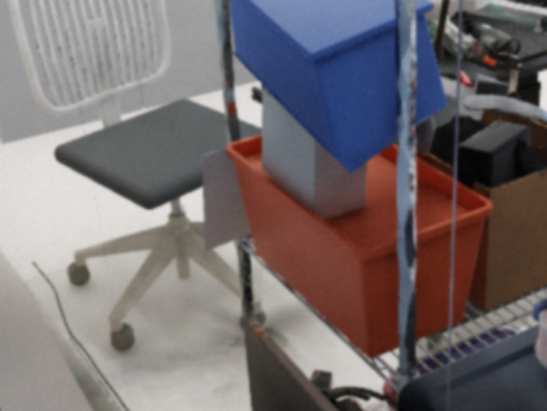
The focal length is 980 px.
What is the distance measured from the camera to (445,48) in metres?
2.321

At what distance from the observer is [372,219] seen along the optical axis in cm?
137.8

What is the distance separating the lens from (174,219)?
2.767 m

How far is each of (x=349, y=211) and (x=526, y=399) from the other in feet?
1.320

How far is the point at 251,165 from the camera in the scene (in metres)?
1.490

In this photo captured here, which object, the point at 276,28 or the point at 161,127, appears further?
the point at 161,127

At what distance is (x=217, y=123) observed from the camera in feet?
9.029

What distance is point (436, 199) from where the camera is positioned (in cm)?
141.7

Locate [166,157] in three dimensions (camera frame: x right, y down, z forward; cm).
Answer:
(-28.1, -12.6, 257.7)

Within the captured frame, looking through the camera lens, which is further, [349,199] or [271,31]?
[349,199]

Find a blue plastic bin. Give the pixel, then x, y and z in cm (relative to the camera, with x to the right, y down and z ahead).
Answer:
[321, 8], at (6.1, -24.9, 123.4)

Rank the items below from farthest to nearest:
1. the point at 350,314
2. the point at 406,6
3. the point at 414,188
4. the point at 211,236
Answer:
the point at 211,236, the point at 350,314, the point at 414,188, the point at 406,6

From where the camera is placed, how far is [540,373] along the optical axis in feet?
3.743

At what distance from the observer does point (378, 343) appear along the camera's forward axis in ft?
4.481

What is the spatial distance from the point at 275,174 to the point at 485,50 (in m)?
0.993

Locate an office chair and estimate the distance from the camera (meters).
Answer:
(135,146), 2.650 meters

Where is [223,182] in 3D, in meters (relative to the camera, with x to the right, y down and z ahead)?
(-0.081, -0.038, 1.594)

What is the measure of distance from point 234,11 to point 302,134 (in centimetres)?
20.3

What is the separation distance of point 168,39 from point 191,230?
1.888ft
